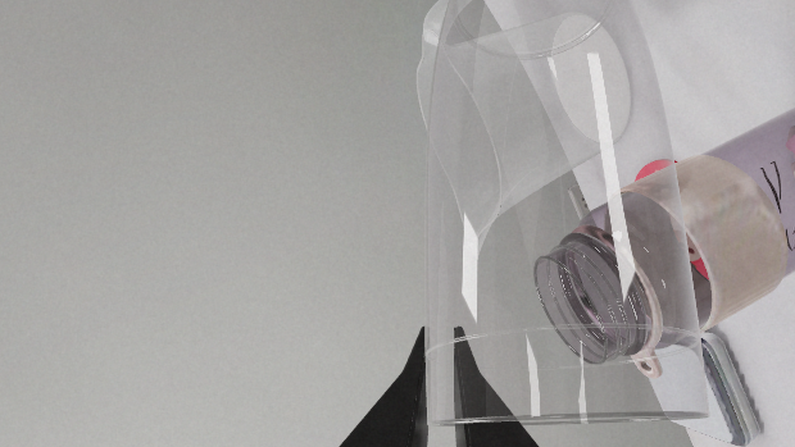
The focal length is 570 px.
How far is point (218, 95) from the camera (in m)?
1.189
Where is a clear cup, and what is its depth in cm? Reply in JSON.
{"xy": [585, 319], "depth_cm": 14.3}
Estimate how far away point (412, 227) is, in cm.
129.9
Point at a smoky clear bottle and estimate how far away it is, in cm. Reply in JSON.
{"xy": [763, 190], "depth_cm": 26.2}
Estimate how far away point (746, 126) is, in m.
0.387
